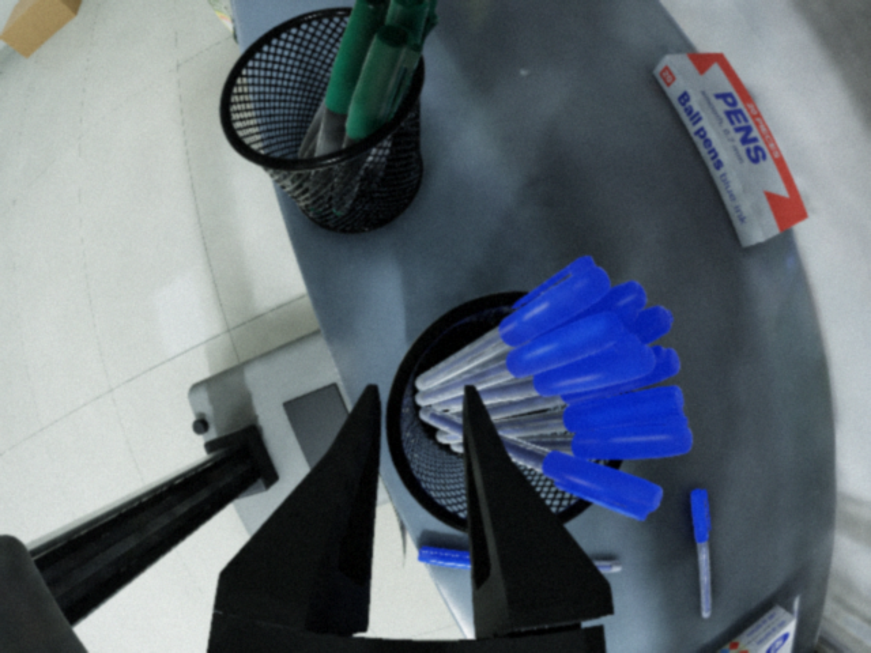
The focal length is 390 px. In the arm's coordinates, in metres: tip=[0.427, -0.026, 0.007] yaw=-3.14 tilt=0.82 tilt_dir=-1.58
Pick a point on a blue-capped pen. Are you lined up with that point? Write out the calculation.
Blue-capped pen: at (481, 374)
Spot straight below the gripper: (424, 376)
Offset right in the image ≈ 0.022 m
Offset up in the image ≈ 0.005 m
Image right, in the arm's axes = (cos(yaw), sin(yaw)) = (cos(-3.14), sin(-3.14)) = (-1.000, -0.002)
Image up, in the arm's axes = (-sin(yaw), cos(yaw)) = (0.002, -1.000)
Move = offset right * image right + offset up * image up = 0.022 * (-1.000, -0.002) + 0.005 * (0.002, -1.000) = (-0.022, -0.005) m
Target = tip + move = (0.427, -0.026) + (-0.022, -0.005) = (0.405, -0.031) m
Length of the move = sqrt((-0.022)^2 + (-0.005)^2) = 0.023 m
Lined up (within 0.02 m)? 0.023 >= 0.02, so no
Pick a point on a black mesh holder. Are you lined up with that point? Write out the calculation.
Black mesh holder: at (380, 221)
Spot straight below the gripper: (424, 376)
Offset right in the image ≈ -0.026 m
Offset up in the image ≈ 0.087 m
Image right, in the arm's axes = (cos(yaw), sin(yaw)) = (cos(-3.14), sin(-3.14)) = (-1.000, -0.002)
Image up, in the arm's axes = (-sin(yaw), cos(yaw)) = (0.002, -1.000)
Move = offset right * image right + offset up * image up = -0.026 * (-1.000, -0.002) + 0.087 * (0.002, -1.000) = (0.026, -0.087) m
Target = tip + move = (0.427, -0.026) + (0.026, -0.087) = (0.453, -0.113) m
Length of the move = sqrt(0.026^2 + (-0.087)^2) = 0.091 m
Lined up (within 0.02 m)? 0.091 >= 0.02, so no
